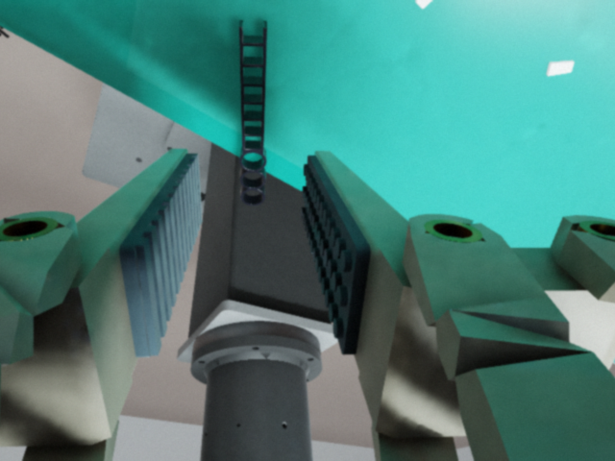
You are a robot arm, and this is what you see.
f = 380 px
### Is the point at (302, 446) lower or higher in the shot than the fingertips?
lower

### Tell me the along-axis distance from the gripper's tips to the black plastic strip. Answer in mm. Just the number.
25

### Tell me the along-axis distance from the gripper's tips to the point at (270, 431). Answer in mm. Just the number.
120

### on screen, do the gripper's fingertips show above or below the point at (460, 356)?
above

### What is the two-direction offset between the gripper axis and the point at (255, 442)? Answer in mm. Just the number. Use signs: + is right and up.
[-5, -251]

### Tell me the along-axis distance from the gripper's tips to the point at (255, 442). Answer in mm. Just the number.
113

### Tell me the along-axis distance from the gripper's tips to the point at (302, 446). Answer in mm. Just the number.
120

